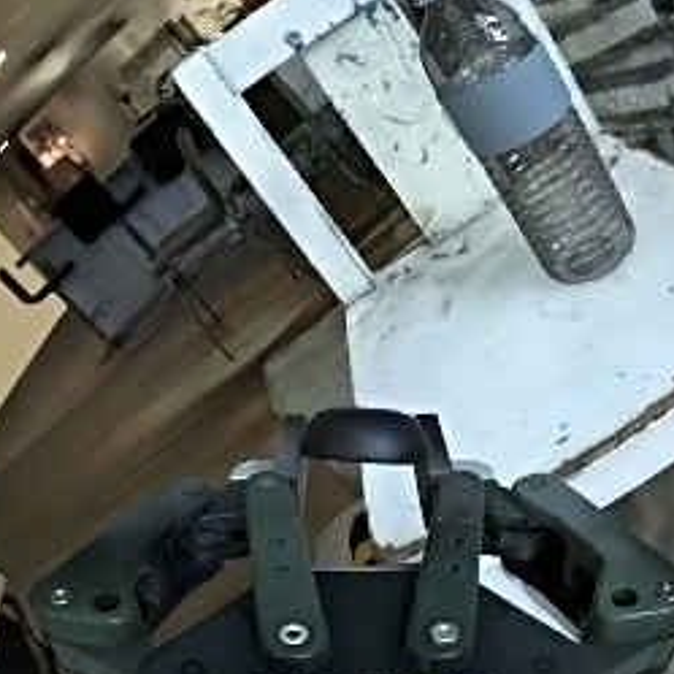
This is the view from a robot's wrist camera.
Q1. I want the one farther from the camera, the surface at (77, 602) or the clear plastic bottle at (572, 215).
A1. clear plastic bottle at (572, 215)

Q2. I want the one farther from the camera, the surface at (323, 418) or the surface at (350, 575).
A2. surface at (323, 418)

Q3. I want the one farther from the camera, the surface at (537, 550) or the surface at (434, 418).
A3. surface at (434, 418)

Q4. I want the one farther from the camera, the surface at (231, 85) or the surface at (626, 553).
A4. surface at (231, 85)

